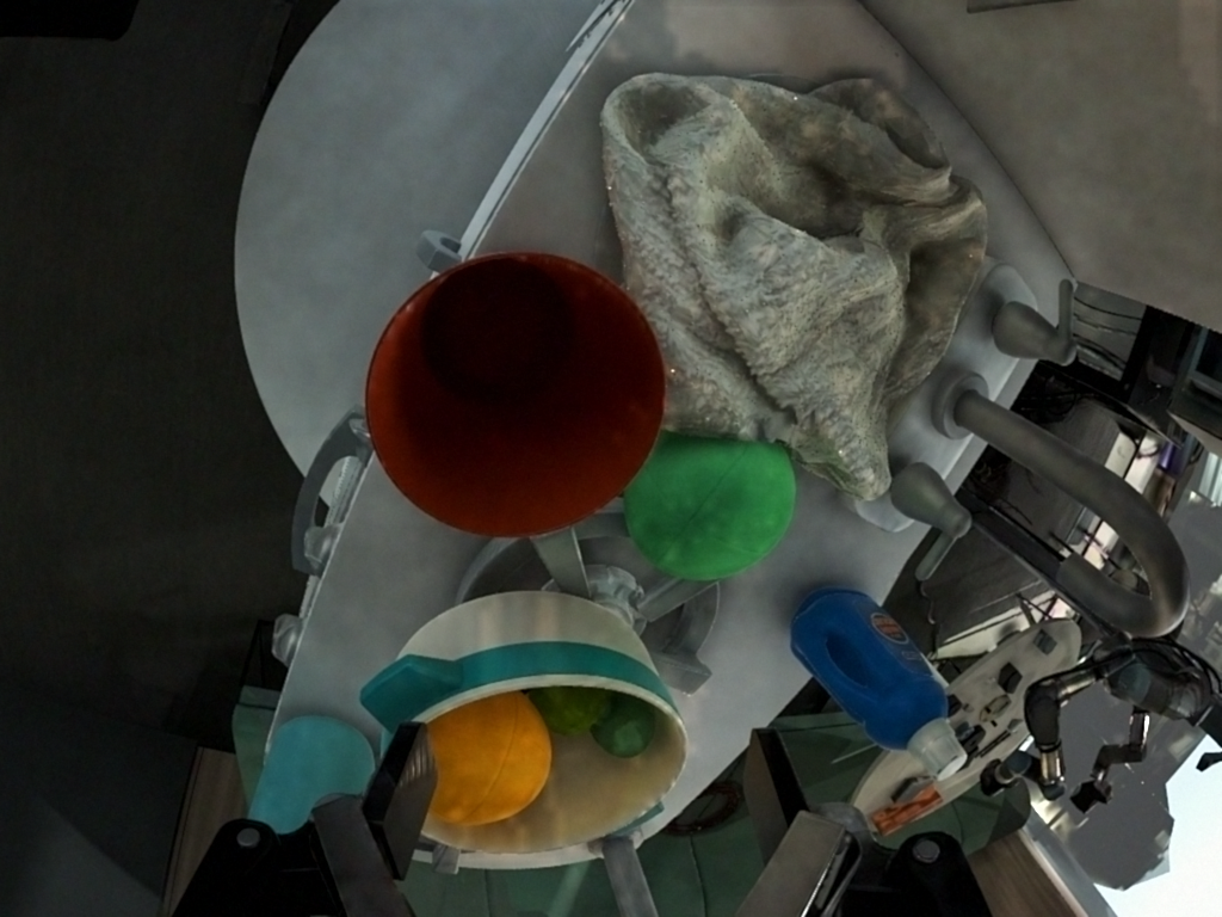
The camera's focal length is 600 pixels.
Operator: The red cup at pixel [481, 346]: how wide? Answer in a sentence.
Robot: Measured across, the red cup at pixel [481, 346] comes to 77 mm.
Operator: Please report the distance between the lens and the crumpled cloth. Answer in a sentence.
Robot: The crumpled cloth is at a depth of 220 mm.
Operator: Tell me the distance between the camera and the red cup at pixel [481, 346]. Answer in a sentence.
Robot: Judging by eye, the red cup at pixel [481, 346] is 218 mm from the camera.
